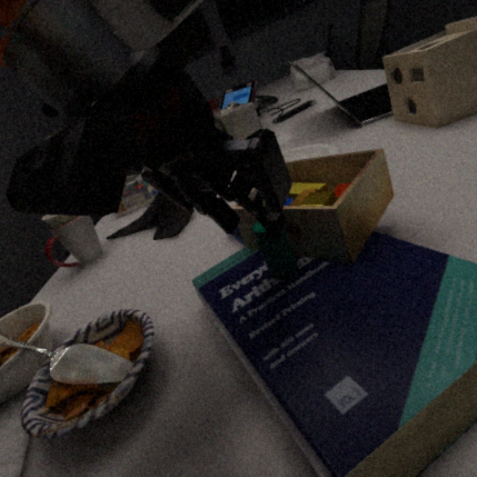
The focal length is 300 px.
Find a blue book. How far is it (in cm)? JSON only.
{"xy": [408, 347], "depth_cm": 19.6}
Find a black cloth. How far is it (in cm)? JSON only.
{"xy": [170, 214], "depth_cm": 66.9}
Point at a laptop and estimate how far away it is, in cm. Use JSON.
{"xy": [374, 111], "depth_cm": 76.7}
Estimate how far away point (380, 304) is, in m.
0.233
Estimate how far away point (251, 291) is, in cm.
30.7
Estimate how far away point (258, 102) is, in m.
1.591
